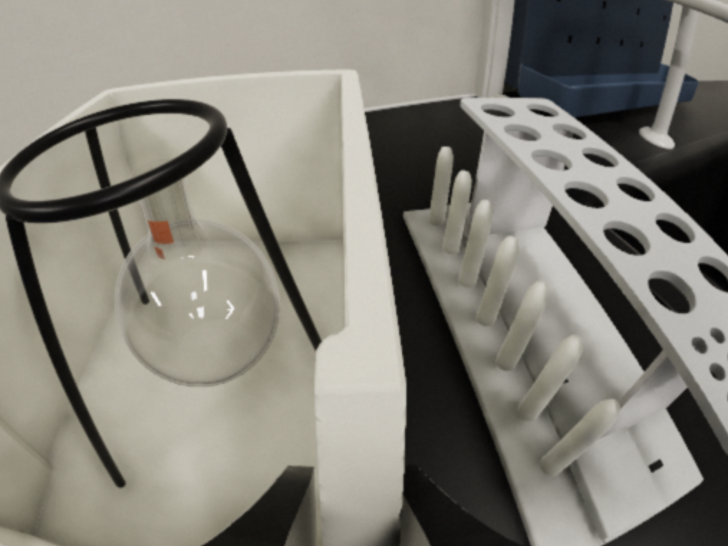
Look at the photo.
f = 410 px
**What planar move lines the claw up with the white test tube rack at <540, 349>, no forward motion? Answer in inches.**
4.0 inches right and 0.1 inches up, roughly.

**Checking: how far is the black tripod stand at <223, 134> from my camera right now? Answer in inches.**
4.6 inches or so.

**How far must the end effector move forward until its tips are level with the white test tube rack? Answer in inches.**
Approximately 4.5 inches.

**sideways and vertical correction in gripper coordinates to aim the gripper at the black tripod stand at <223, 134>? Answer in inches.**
It's 1.5 inches left and 3.6 inches up in the gripper's frame.

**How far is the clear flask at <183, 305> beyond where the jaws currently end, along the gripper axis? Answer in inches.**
Estimated 2.3 inches.

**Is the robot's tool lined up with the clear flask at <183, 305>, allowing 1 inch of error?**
No

